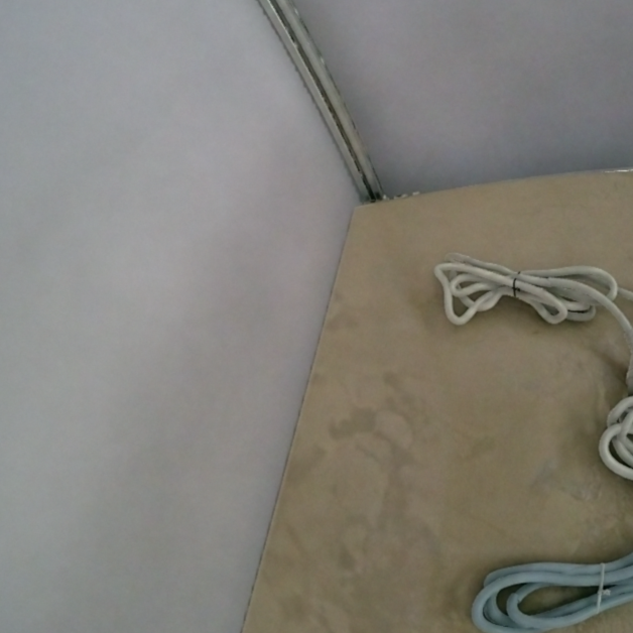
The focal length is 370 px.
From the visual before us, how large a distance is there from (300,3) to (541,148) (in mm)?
398

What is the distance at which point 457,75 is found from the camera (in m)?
0.400

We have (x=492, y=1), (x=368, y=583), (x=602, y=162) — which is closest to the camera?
(x=368, y=583)

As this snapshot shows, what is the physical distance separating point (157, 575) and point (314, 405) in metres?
0.217

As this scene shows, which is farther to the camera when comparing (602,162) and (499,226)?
(602,162)

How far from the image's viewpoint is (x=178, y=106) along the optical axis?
0.247 m

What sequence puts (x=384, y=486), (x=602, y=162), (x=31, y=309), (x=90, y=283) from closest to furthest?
(x=31, y=309) → (x=90, y=283) → (x=384, y=486) → (x=602, y=162)

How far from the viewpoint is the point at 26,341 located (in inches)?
5.81

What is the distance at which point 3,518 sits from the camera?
0.117 m

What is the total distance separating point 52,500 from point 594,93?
0.695m

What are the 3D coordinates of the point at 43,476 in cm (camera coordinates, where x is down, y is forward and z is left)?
(8.2, 14.4, 14.3)

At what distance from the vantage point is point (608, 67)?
1.008 ft

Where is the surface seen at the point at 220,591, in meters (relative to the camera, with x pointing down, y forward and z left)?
(0.224, 0.238, 0.080)

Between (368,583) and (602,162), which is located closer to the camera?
(368,583)

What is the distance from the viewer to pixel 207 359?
0.874 feet

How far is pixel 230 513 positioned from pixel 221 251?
0.213m

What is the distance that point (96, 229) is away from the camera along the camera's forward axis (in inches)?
7.43

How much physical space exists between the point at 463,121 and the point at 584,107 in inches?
7.40

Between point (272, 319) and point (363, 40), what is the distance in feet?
1.249

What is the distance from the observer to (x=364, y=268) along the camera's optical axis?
0.449 meters

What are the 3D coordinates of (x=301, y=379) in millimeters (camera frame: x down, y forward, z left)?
(66, 384, 15)

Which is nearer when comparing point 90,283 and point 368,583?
point 90,283

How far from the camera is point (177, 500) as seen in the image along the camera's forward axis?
0.223 metres
